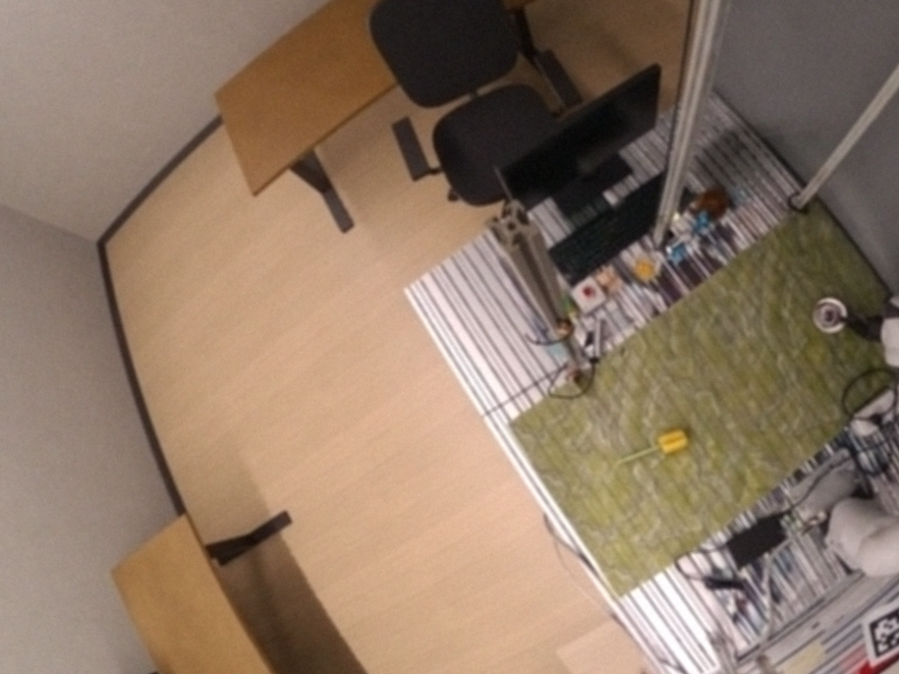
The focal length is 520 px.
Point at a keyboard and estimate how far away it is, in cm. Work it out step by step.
Pixel: (603, 227)
Endpoints: (604, 210), (628, 246)
Size in the image = √((628 − 604)² + (246 − 210)²) = 43 px
Real size ≈ 13.1 cm
Distance = focal length × real size / size in the image = 520 × 13.1 / 43 = 158.4 cm
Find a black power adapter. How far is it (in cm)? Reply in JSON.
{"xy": [741, 545], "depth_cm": 125.7}
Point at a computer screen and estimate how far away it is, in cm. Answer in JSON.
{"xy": [578, 141], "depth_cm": 125.6}
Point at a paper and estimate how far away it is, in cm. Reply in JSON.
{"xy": [892, 629], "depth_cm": 119.5}
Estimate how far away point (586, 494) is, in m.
1.384
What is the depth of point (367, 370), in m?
2.368
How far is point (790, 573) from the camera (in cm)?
123.3
